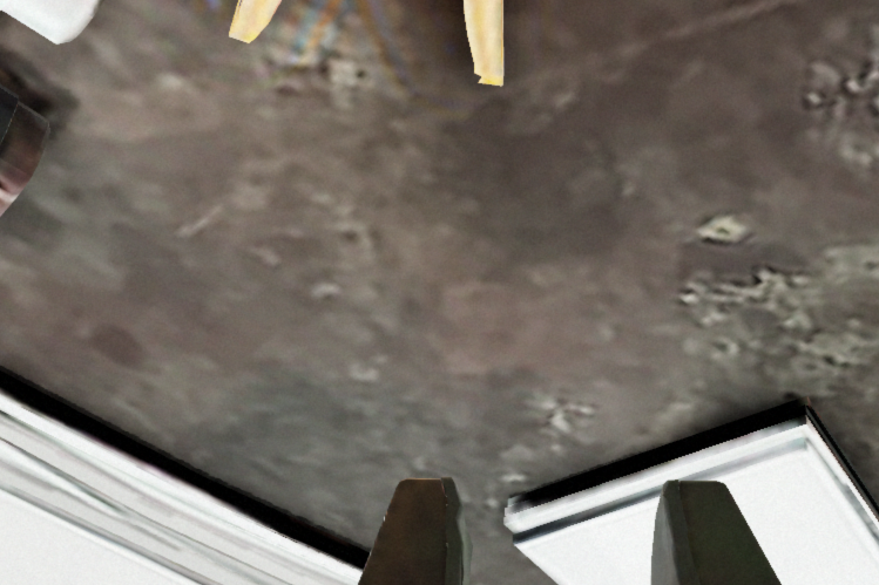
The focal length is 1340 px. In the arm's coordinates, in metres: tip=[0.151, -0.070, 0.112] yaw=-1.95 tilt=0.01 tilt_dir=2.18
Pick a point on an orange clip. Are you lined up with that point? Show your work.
Orange clip: pixel (480, 25)
Where the gripper would land: (547, 23)
Offset right in the picture ≈ -0.008 m
Offset up in the picture ≈ 0.009 m
Picture right, in the arm's axes = (cos(yaw), sin(yaw)) = (cos(-1.95), sin(-1.95)) = (-0.370, -0.929)
Picture up, in the arm's axes = (-sin(yaw), cos(yaw)) = (0.929, -0.370)
Move = offset right · picture right + offset up · picture up = -0.008 · (-0.370, -0.929) + 0.009 · (0.929, -0.370) = (0.011, 0.004) m
Target = tip + move = (0.151, -0.070) + (0.011, 0.004) = (0.162, -0.066) m
Length of the move = √(0.011² + 0.004²) = 0.012 m
Lined up (within 0.02 m)? 0.012 < 0.02, so yes
